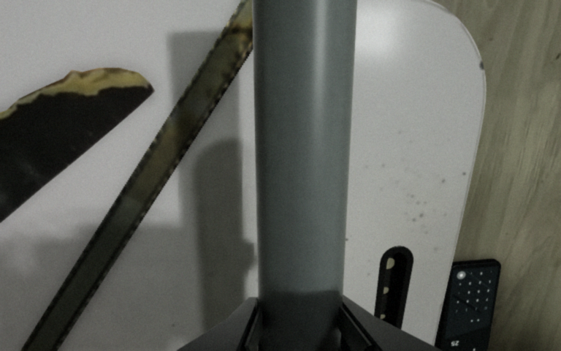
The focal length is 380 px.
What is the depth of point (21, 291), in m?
0.228
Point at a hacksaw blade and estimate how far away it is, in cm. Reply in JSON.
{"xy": [68, 300], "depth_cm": 23.2}
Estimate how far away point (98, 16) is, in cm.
19.5
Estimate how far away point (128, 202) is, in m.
0.221
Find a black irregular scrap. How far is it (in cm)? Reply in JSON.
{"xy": [58, 108], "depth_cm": 20.3}
